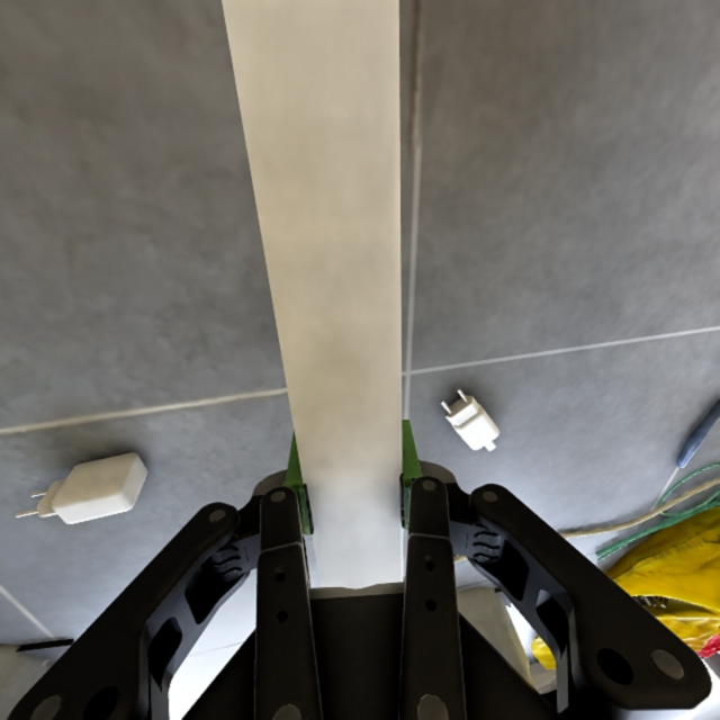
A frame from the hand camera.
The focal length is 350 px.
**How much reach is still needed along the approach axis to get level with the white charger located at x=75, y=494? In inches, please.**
2.6 inches

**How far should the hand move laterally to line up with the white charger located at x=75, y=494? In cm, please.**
20.0 centimeters left

